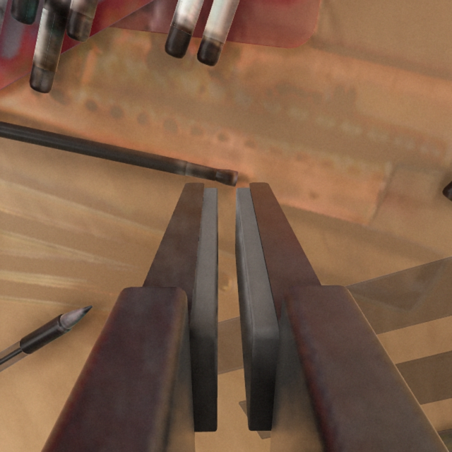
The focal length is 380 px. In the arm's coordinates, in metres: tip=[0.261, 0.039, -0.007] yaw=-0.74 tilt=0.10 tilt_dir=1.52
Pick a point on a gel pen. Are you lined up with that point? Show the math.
Gel pen: pixel (9, 357)
Going straight down, the gripper lands at: (233, 171)
Offset right in the picture: about -0.100 m
Offset up in the picture: about -0.085 m
Picture right, in the arm's axes = (cos(yaw), sin(yaw)) = (cos(-0.74), sin(-0.74)) = (0.738, -0.674)
Picture up, in the arm's axes = (-sin(yaw), cos(yaw)) = (0.674, 0.738)
Move = offset right * picture right + offset up * picture up = -0.100 * (0.738, -0.674) + (-0.085) * (0.674, 0.738) = (-0.131, 0.005) m
New position = tip + move = (0.261, 0.039) + (-0.131, 0.005) = (0.130, 0.044) m
Length of the move = sqrt((-0.131)^2 + 0.005^2) = 0.131 m
Lined up (within 0.02 m)? 0.131 >= 0.02, so no
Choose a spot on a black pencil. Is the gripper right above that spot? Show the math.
Black pencil: pixel (176, 43)
Going straight down, the gripper lands at: (233, 171)
Offset right in the picture: about -0.017 m
Offset up in the picture: about 0.042 m
Picture right, in the arm's axes = (cos(yaw), sin(yaw)) = (cos(-0.74), sin(-0.74)) = (0.738, -0.674)
Picture up, in the arm's axes = (-sin(yaw), cos(yaw)) = (0.674, 0.738)
Move = offset right * picture right + offset up * picture up = -0.017 * (0.738, -0.674) + 0.042 * (0.674, 0.738) = (0.016, 0.042) m
New position = tip + move = (0.261, 0.039) + (0.016, 0.042) = (0.277, 0.081) m
Length of the move = sqrt(0.016^2 + 0.042^2) = 0.045 m
Lined up (within 0.02 m)? 0.045 >= 0.02, so no
